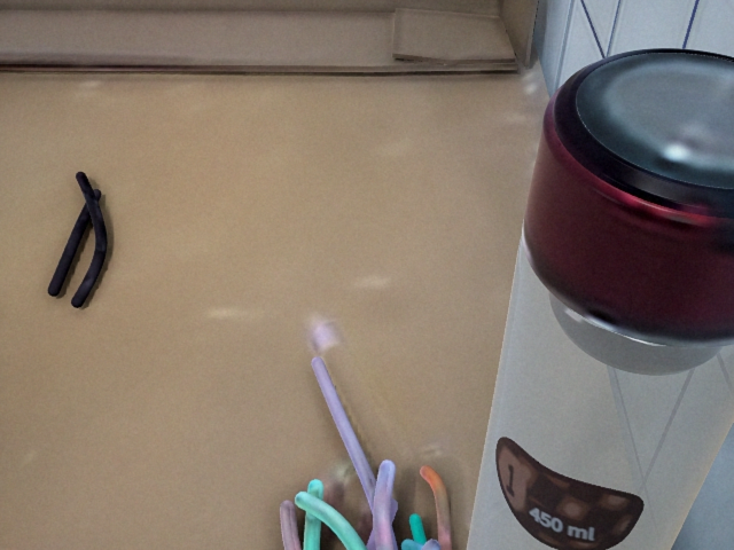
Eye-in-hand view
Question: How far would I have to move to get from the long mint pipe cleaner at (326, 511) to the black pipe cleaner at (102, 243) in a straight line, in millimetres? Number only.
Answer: 220

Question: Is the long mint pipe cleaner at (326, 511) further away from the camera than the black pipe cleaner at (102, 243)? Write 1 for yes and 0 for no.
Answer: 0

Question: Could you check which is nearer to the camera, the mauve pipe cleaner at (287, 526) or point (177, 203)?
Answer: mauve pipe cleaner at (287, 526)

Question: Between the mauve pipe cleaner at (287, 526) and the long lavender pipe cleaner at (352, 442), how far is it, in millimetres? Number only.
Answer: 50

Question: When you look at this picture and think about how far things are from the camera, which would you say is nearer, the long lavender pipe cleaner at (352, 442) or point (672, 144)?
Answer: point (672, 144)

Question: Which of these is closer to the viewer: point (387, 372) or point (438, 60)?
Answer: point (387, 372)

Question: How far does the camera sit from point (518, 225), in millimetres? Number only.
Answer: 494

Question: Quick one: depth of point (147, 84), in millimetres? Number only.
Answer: 605

